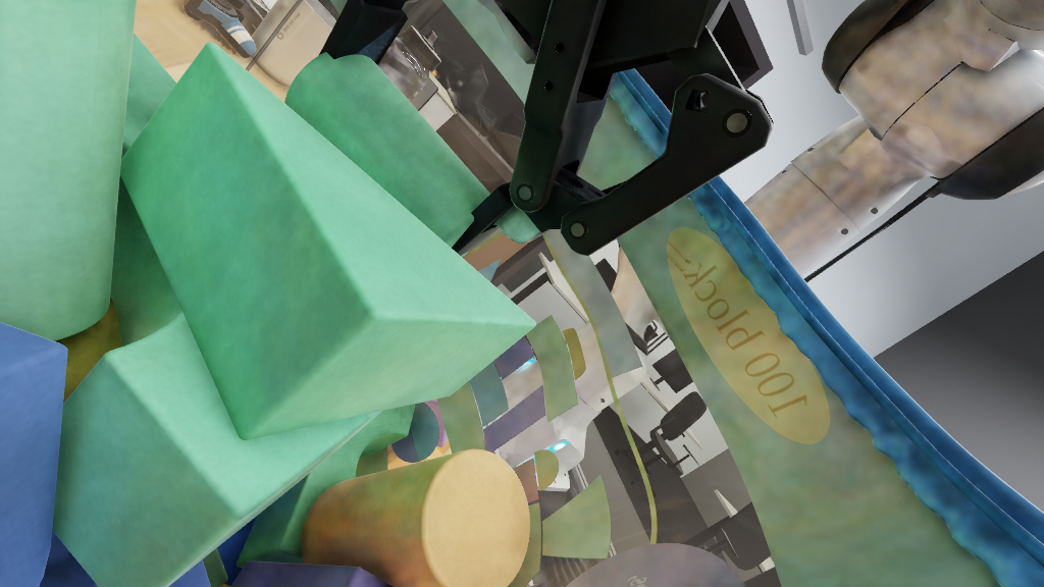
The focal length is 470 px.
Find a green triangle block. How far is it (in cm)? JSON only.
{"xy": [261, 290], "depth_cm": 8.8}
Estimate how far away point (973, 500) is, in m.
0.088
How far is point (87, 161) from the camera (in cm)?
9.2
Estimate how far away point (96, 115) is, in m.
0.090
